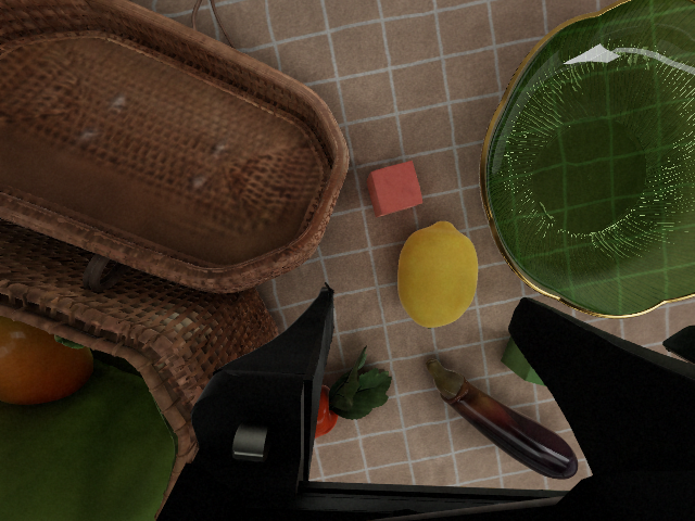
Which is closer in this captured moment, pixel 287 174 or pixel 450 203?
pixel 287 174

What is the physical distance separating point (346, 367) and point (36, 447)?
0.758ft

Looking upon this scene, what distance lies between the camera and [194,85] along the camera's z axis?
0.20 metres

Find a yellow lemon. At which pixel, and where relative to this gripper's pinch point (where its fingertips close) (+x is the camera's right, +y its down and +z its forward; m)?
(452,271), offset (0.037, -0.014, 0.053)

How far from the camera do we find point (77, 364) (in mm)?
203

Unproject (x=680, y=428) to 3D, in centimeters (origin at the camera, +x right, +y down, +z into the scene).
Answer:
(8.5, 4.3, 6.2)

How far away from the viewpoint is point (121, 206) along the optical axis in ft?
0.51

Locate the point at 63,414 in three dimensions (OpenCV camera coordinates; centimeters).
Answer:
(-22.4, 12.1, 19.1)

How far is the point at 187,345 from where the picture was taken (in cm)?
12.6

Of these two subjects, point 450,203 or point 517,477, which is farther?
point 517,477

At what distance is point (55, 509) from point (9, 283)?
0.488ft

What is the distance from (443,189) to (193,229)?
211mm

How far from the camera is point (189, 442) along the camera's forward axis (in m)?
0.12

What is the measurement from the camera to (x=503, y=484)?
0.872ft

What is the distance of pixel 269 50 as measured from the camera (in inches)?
8.43

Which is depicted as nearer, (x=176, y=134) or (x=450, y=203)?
(x=176, y=134)

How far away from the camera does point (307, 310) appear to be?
0.296ft

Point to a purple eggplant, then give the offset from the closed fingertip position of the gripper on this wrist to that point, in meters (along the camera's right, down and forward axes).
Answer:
[493, 423], offset (0.093, 0.125, 0.096)

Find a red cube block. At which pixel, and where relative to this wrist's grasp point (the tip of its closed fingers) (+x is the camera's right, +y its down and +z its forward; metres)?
[390, 180], offset (-0.004, -0.087, 0.072)

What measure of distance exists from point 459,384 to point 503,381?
2.50 inches
